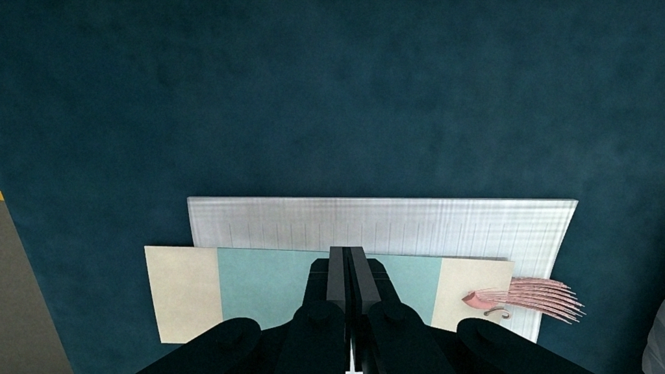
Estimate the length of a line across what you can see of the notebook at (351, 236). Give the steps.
Actual span ≈ 21.2 cm
Opposite edges: (192, 235), (562, 239)
Span in pixels = √((562 − 192)² + (239 − 235)²) = 370 px
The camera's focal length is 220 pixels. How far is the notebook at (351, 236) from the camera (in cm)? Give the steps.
Distance from the camera = focal length × actual span ÷ span in pixels = 220 × 21.2 ÷ 370 = 12.6 cm
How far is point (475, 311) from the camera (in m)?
0.13
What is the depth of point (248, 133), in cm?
11.4
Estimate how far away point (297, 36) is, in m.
0.10
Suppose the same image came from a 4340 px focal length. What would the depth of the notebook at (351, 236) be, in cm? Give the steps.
Distance from the camera = focal length × actual span ÷ span in pixels = 4340 × 21.2 ÷ 370 = 248.7 cm
